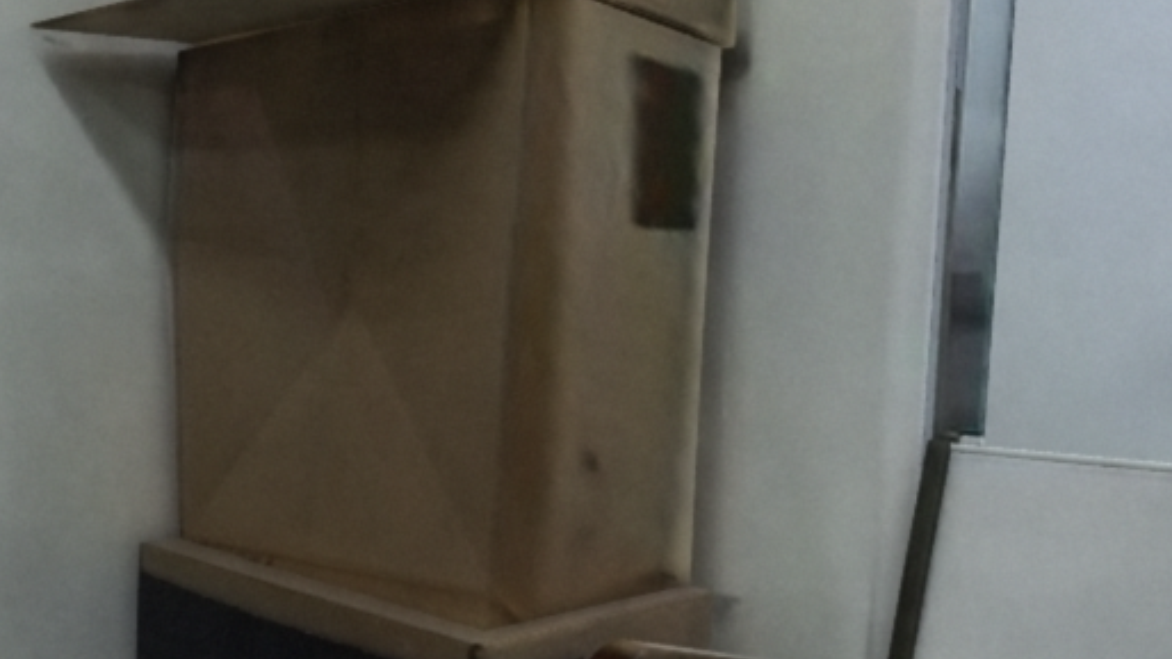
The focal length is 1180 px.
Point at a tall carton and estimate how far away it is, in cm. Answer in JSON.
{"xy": [429, 375], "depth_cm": 105.5}
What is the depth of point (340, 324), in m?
1.16
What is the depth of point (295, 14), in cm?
113.7
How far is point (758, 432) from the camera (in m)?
1.24
